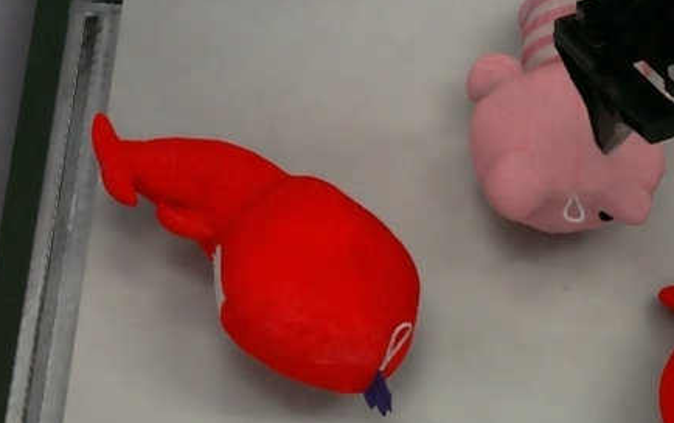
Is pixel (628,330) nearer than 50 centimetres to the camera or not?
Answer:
No
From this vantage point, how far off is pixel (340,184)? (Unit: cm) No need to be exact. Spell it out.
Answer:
One hundred two centimetres
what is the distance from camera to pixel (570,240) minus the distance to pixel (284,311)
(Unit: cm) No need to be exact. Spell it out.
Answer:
Fourteen centimetres
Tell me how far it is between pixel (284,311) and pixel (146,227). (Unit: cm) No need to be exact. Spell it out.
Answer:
Seventeen centimetres
